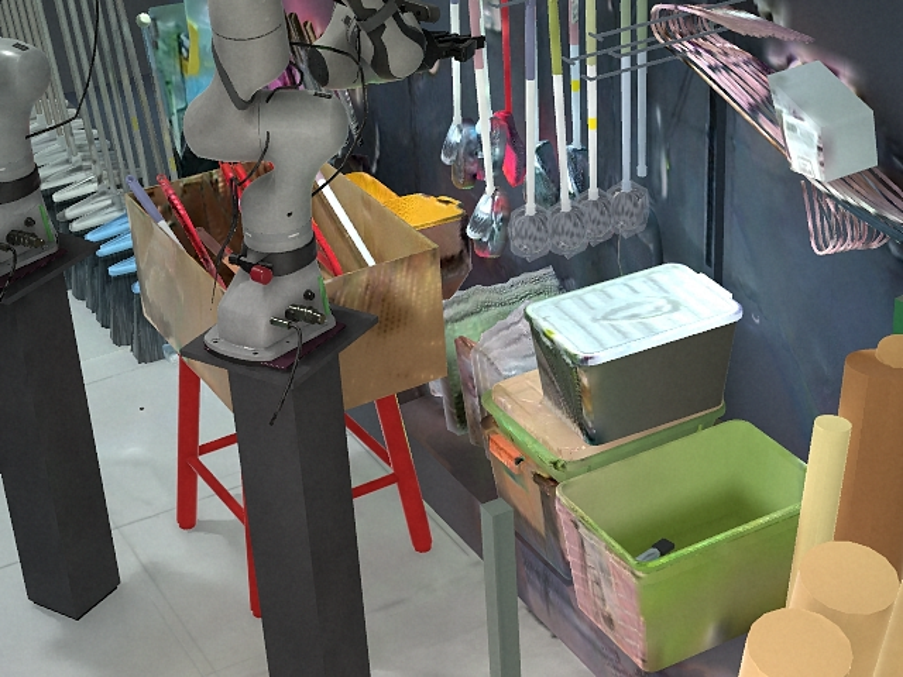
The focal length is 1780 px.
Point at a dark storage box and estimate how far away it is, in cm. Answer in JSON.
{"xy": [573, 397], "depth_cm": 310.4}
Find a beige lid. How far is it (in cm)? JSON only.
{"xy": [511, 395], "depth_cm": 328.6}
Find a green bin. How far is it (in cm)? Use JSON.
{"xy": [755, 584], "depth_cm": 307.2}
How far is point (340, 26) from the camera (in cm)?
293.5
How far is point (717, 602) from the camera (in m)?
3.04
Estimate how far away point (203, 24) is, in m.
4.21
